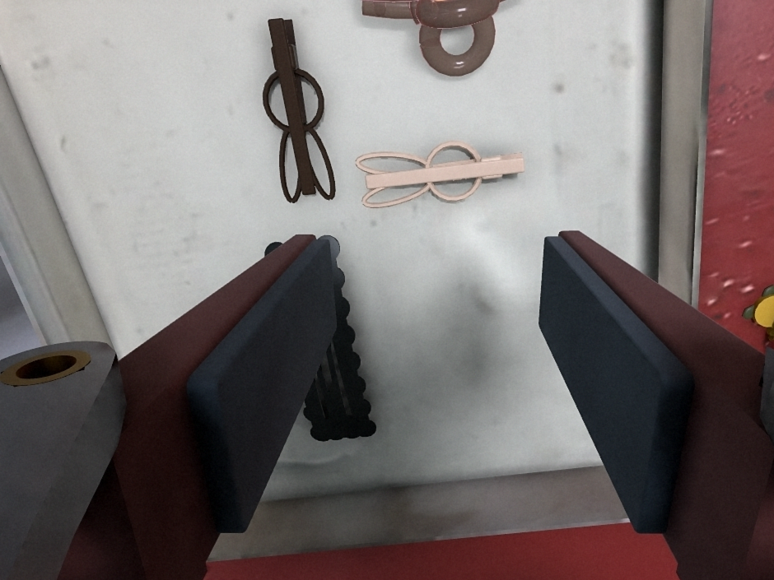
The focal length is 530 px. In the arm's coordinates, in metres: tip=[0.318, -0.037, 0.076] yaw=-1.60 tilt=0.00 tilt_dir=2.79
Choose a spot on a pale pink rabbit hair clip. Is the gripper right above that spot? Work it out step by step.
Pale pink rabbit hair clip: pixel (456, 173)
Where the gripper would land: (436, 209)
Gap right in the picture ≈ 0.007 m
Gap up in the picture ≈ 0.012 m
Picture right, in the arm's axes = (cos(yaw), sin(yaw)) = (cos(-1.60), sin(-1.60)) = (-0.029, -1.000)
Picture up, in the arm's axes = (-sin(yaw), cos(yaw)) = (1.000, -0.029)
Move = gap right × picture right + gap up × picture up = 0.007 × (-0.029, -1.000) + 0.012 × (1.000, -0.029) = (0.012, -0.007) m
New position = tip + move = (0.318, -0.037) + (0.012, -0.007) = (0.330, -0.044) m
Length of the move = √(0.012² + (-0.007)²) = 0.014 m
Lined up (within 0.02 m)? 0.014 < 0.02, so yes
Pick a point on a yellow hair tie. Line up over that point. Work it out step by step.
Yellow hair tie: pixel (770, 306)
Where the gripper would land: (436, 209)
Gap right in the picture ≈ 0.122 m
Gap up in the picture ≈ -0.037 m
Picture right, in the arm's axes = (cos(yaw), sin(yaw)) = (cos(-1.60), sin(-1.60)) = (-0.029, -1.000)
Picture up, in the arm's axes = (-sin(yaw), cos(yaw)) = (1.000, -0.029)
Move = gap right × picture right + gap up × picture up = 0.122 × (-0.029, -1.000) + (-0.037) × (1.000, -0.029) = (-0.041, -0.121) m
New position = tip + move = (0.318, -0.037) + (-0.041, -0.121) = (0.277, -0.158) m
Length of the move = √((-0.041)² + (-0.121)²) = 0.128 m
Lined up to begin with (within 0.02 m)? 0.128 ≥ 0.02, so no
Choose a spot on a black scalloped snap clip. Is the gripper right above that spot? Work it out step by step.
Black scalloped snap clip: pixel (336, 424)
Where the gripper would land: (436, 209)
Gap right in the picture ≈ -0.041 m
Gap up in the picture ≈ -0.086 m
Picture right, in the arm's axes = (cos(yaw), sin(yaw)) = (cos(-1.60), sin(-1.60)) = (-0.029, -1.000)
Picture up, in the arm's axes = (-sin(yaw), cos(yaw)) = (1.000, -0.029)
Move = gap right × picture right + gap up × picture up = -0.041 × (-0.029, -1.000) + (-0.086) × (1.000, -0.029) = (-0.085, 0.043) m
New position = tip + move = (0.318, -0.037) + (-0.085, 0.043) = (0.233, 0.006) m
Length of the move = √((-0.085)² + 0.043²) = 0.095 m
Lined up (within 0.02 m)? 0.095 ≥ 0.02, so no
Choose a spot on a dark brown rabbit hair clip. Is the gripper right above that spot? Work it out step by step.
Dark brown rabbit hair clip: pixel (282, 56)
Where the gripper would land: (436, 209)
Gap right in the picture ≈ -0.046 m
Gap up in the picture ≈ 0.048 m
Picture right, in the arm's axes = (cos(yaw), sin(yaw)) = (cos(-1.60), sin(-1.60)) = (-0.029, -1.000)
Picture up, in the arm's axes = (-sin(yaw), cos(yaw)) = (1.000, -0.029)
Move = gap right × picture right + gap up × picture up = -0.046 × (-0.029, -1.000) + 0.048 × (1.000, -0.029) = (0.049, 0.045) m
New position = tip + move = (0.318, -0.037) + (0.049, 0.045) = (0.367, 0.008) m
Length of the move = √(0.049² + 0.045²) = 0.067 m
Lined up (within 0.02 m)? 0.067 ≥ 0.02, so no
